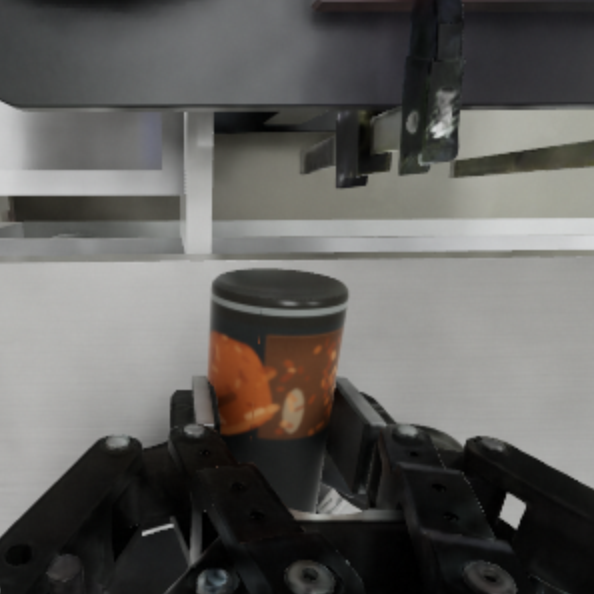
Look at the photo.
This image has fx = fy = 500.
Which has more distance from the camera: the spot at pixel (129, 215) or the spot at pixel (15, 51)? The spot at pixel (129, 215)
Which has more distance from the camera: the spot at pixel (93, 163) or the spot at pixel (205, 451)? The spot at pixel (93, 163)
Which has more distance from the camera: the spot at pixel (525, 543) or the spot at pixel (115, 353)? The spot at pixel (115, 353)
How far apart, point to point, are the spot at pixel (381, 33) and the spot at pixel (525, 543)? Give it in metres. 0.236 m
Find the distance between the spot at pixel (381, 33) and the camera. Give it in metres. 0.275 m
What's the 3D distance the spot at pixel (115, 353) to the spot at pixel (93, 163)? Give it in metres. 0.228 m
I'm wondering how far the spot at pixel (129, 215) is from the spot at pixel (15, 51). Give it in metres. 0.959 m
